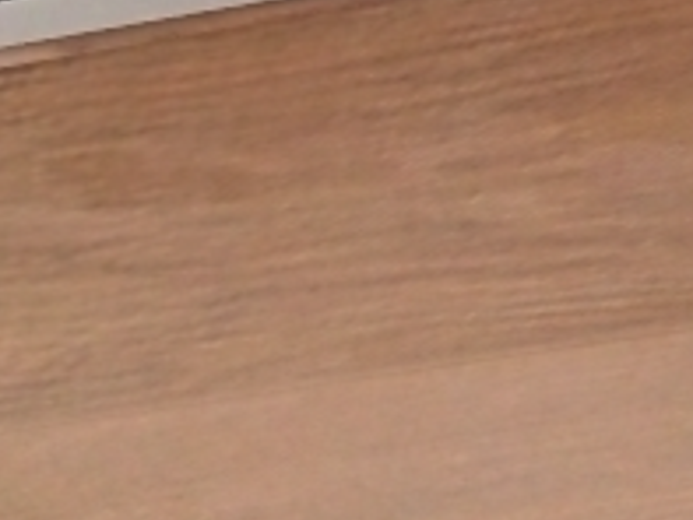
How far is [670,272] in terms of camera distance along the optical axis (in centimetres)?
174.8

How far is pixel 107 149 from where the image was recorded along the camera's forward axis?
1.824m

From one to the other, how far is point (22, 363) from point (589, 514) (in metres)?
0.208

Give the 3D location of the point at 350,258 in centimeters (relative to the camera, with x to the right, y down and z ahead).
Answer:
(0.1, -0.1, 178.7)

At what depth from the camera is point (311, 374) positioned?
1785 mm

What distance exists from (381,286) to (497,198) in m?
0.049

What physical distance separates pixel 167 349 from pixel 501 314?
0.117 meters

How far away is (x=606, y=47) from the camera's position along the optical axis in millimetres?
1769

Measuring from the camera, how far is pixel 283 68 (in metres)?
1.807

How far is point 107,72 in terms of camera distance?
1.829 m

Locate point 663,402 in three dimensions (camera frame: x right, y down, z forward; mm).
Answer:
(102, 46, 1741)

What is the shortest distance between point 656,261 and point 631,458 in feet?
0.213

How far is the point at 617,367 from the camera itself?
1749 mm

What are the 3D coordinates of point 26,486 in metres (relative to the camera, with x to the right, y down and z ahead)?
(-0.107, 0.076, 1.812)

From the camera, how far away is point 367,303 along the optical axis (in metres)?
1.782

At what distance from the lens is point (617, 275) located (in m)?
1.754

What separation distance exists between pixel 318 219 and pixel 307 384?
2.18 inches

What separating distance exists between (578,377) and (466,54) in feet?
0.384
